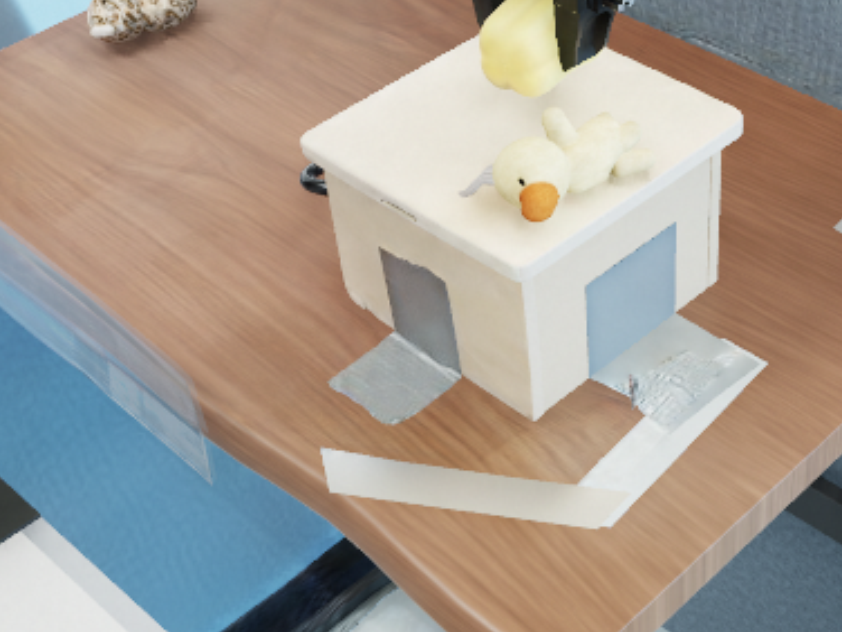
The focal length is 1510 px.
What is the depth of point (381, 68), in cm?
93.6
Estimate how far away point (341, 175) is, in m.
0.689
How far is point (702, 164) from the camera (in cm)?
71.0
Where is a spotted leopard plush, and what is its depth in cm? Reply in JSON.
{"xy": [113, 19], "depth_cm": 94.7}
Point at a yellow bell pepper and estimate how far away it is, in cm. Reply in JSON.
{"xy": [520, 19], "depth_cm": 66.8}
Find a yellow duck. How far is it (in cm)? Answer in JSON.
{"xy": [518, 173], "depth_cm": 63.0}
